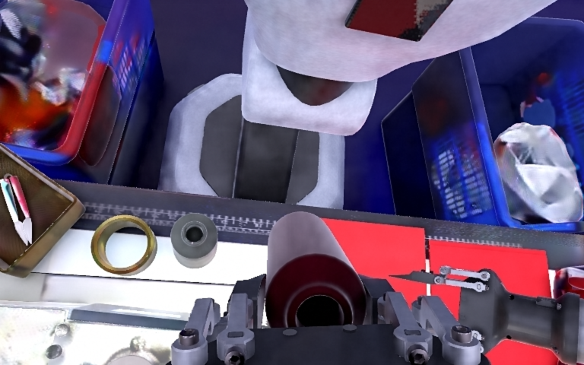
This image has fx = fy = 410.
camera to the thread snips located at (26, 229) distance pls 54.3 cm, roughly.
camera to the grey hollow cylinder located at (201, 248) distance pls 46.1 cm, roughly.
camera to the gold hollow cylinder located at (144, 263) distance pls 52.6 cm, roughly.
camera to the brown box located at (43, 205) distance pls 56.0 cm, roughly.
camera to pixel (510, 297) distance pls 44.0 cm, roughly.
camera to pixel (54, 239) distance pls 53.7 cm, roughly.
